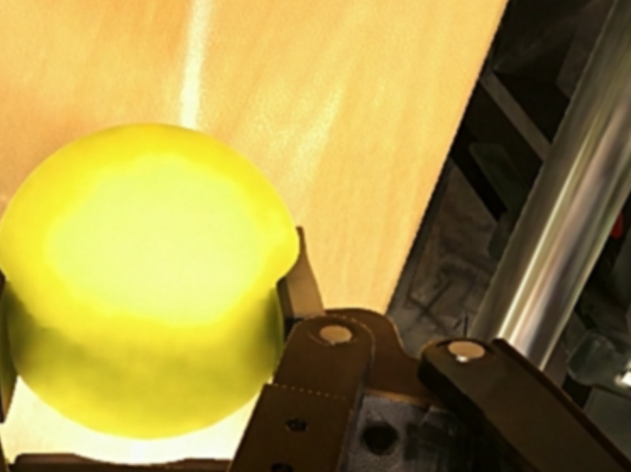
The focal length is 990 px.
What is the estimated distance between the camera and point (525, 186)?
59.0cm

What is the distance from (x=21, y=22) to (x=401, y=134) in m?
0.098

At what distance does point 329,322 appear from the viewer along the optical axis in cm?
15.8

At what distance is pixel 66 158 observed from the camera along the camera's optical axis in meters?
0.171

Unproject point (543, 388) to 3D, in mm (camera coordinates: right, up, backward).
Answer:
(32, -21, -144)

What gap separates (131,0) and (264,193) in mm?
79

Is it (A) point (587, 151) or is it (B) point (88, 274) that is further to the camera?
(A) point (587, 151)

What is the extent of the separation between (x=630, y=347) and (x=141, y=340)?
1.028ft

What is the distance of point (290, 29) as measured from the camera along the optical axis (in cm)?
23.7

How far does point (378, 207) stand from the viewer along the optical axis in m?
0.262

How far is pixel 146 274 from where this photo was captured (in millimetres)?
157

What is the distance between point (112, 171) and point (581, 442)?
83mm

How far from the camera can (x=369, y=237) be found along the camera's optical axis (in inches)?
10.49

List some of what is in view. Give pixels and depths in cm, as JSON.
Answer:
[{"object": "yellow ball", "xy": [148, 241], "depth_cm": 15.8}]

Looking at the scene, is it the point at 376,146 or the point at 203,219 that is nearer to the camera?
the point at 203,219

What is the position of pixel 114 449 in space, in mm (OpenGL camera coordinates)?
(-60, -63, -290)

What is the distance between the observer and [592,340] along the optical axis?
0.431 m

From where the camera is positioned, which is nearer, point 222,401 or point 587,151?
point 222,401
